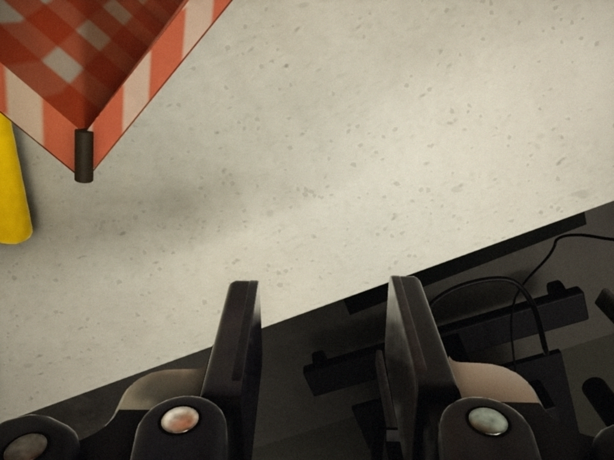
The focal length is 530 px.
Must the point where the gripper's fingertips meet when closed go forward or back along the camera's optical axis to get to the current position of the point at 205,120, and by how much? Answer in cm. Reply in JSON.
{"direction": "forward", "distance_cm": 4.8}

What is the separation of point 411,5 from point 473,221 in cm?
7.2

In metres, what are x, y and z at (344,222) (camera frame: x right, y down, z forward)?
(0.013, -0.003, 0.179)

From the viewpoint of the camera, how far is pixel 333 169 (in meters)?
0.17

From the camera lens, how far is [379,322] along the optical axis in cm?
123.2

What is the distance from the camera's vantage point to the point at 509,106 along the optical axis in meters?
0.16

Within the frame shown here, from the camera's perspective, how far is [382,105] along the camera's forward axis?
0.16m

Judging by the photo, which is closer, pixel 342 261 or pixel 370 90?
pixel 370 90

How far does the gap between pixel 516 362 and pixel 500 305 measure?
164 millimetres

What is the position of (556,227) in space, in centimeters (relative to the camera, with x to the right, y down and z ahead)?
(45.9, -0.5, 98.0)

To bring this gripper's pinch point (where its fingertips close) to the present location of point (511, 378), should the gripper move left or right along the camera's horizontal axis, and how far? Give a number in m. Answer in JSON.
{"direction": "right", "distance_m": 0.029}

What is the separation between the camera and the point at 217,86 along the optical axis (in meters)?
0.16

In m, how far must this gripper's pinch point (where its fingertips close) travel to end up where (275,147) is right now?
0.07

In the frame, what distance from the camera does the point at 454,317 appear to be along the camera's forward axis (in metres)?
1.22

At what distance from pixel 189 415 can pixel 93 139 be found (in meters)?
0.04

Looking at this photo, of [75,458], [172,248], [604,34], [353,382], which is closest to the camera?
[75,458]

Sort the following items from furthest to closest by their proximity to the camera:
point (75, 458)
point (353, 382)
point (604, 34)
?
1. point (353, 382)
2. point (604, 34)
3. point (75, 458)

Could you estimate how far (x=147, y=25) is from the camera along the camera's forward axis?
100 millimetres

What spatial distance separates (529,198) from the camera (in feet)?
0.57

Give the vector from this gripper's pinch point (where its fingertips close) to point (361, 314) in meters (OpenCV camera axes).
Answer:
(0.122, 0.176, 1.107)

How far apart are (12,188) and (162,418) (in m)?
0.13

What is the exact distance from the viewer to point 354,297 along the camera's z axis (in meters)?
1.05

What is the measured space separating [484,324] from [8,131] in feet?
3.34

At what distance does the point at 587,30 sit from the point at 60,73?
144 mm

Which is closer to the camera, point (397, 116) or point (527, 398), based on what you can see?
point (527, 398)

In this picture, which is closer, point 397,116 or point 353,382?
point 397,116

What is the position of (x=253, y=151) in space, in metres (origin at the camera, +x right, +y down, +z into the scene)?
(-0.017, -0.025, 0.169)
